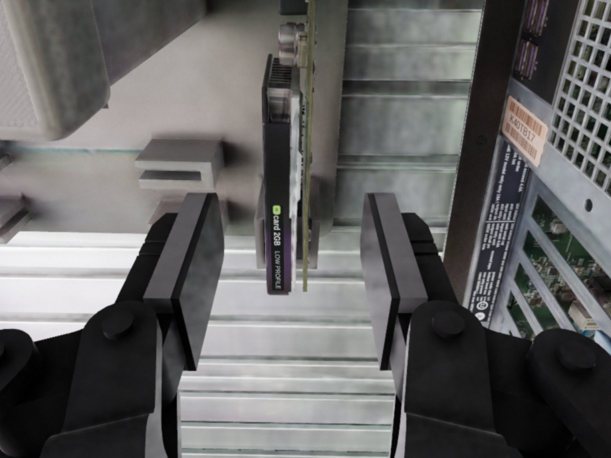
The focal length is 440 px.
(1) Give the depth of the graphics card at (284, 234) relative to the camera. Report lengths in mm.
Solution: Approx. 163 mm.
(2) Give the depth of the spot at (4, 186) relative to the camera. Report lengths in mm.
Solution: Approx. 240 mm.
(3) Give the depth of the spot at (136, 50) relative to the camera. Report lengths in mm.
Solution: Approx. 117 mm.
